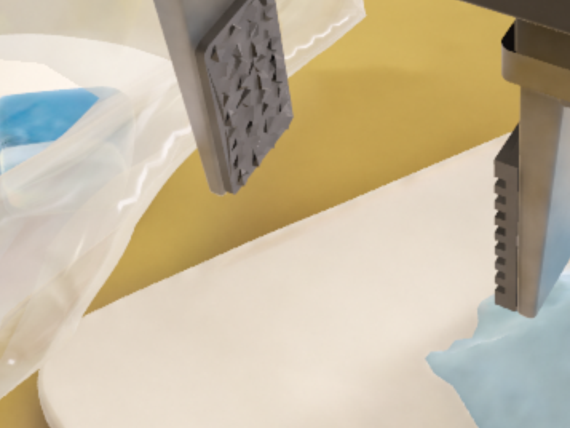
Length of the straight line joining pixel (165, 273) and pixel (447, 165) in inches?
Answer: Roughly 2.9 inches in a straight line.
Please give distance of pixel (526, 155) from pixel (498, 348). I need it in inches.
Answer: Estimated: 3.6 inches.
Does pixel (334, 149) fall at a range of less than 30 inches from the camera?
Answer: yep
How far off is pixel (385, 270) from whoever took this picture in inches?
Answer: 13.5 inches or so.
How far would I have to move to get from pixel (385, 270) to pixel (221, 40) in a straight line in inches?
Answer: Looks like 3.9 inches.
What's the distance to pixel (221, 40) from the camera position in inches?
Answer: About 10.3 inches.
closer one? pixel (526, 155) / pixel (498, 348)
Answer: Should be pixel (526, 155).
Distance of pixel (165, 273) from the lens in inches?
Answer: 14.1 inches or so.
